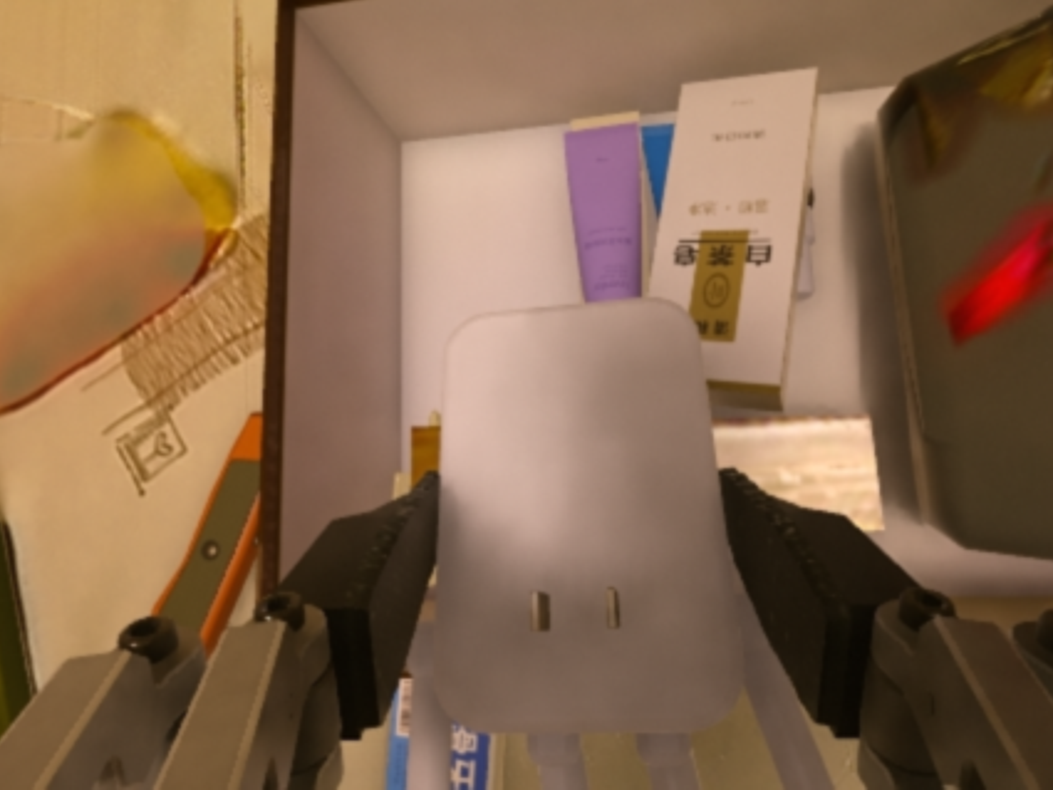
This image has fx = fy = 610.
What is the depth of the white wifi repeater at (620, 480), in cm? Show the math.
Physical size ≈ 8.2 cm
Edges: (620, 299), (620, 733)
Apparent size = 733 − 299 = 434 px
Depth = focal length × physical size / apparent size = 610 × 8.2 / 434 = 11.5 cm
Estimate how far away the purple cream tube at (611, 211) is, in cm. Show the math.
Physical size ≈ 3.1 cm
Edges: (572, 215), (641, 209)
Apparent size = √((641 − 572)² + (215 − 209)²) = 69 px
Depth = focal length × physical size / apparent size = 610 × 3.1 / 69 = 27.4 cm
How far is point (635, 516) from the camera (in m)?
0.115
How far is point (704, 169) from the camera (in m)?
0.255
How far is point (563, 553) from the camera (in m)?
0.115
